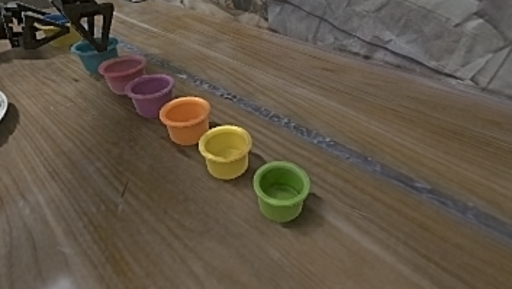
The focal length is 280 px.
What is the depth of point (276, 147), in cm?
33.2
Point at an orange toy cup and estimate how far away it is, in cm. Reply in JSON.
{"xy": [186, 114], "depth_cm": 36.4}
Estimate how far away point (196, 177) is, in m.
0.295
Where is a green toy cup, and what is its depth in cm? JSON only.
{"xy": [280, 186], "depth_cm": 27.6}
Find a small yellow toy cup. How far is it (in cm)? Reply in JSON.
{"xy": [234, 159], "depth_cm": 26.7}
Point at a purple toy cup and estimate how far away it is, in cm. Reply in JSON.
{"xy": [147, 92], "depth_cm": 41.0}
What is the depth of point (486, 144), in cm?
33.1
